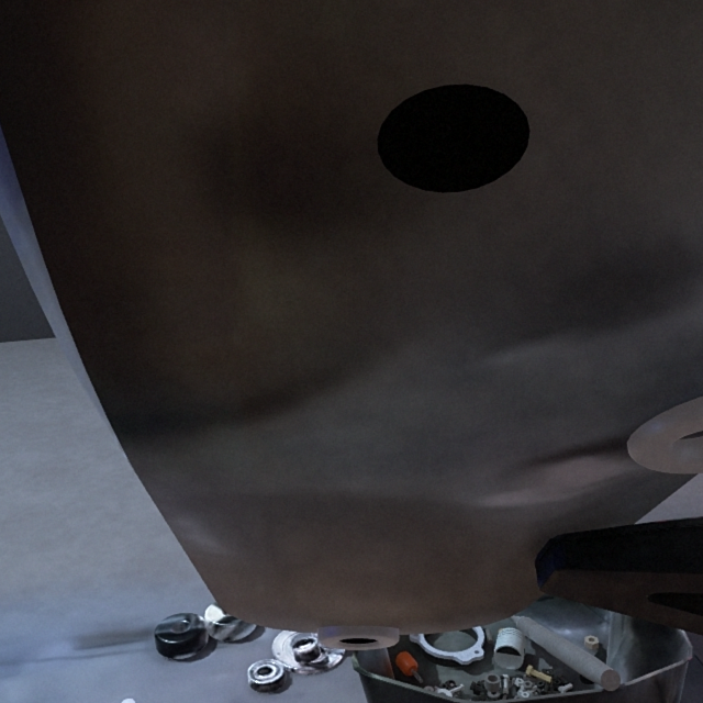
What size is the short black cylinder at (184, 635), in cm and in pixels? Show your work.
True size ≈ 8.1 cm
Edges: (153, 635), (208, 635)
Size in pixels = 208 − 153 = 55 px
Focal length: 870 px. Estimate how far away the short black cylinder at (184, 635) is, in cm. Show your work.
Distance = focal length × true size ÷ size in pixels = 870 × 8.1 ÷ 55 = 128.1 cm
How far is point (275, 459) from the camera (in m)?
0.095
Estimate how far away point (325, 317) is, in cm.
6.9
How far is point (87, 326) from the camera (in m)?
0.076
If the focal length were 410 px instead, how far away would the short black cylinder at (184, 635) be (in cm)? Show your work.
Distance = focal length × true size ÷ size in pixels = 410 × 8.1 ÷ 55 = 60.4 cm
